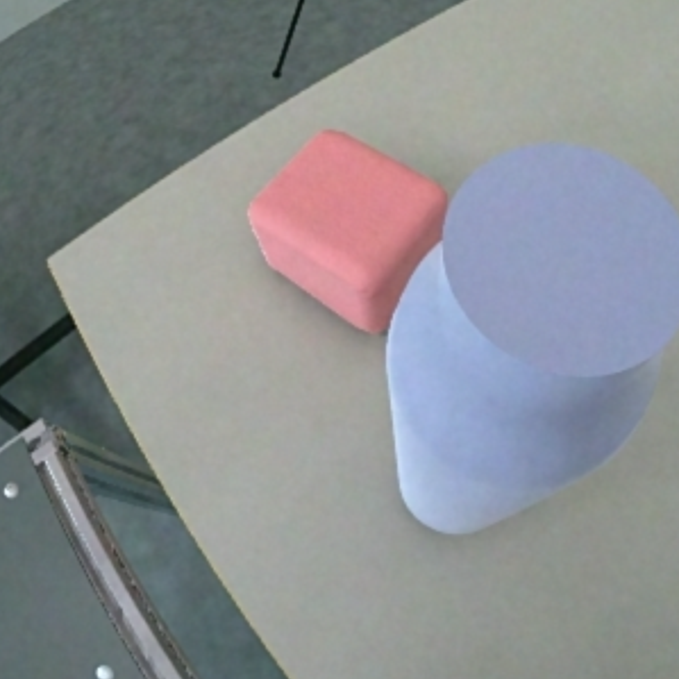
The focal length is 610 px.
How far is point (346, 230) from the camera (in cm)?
34.2
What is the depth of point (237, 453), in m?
0.369
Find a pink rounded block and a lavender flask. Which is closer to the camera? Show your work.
Pink rounded block: at (366, 260), depth ≈ 33.1 cm
Lavender flask: at (503, 418), depth ≈ 11.8 cm
Depths: 11.8 < 33.1
Closer to the camera: lavender flask
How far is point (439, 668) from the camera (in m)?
0.291
